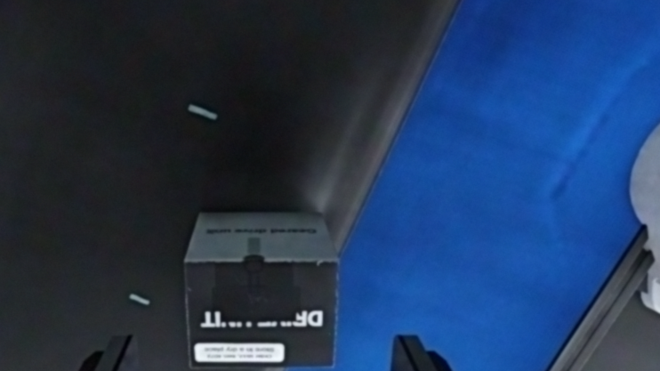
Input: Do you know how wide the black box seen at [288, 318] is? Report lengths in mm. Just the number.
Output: 57
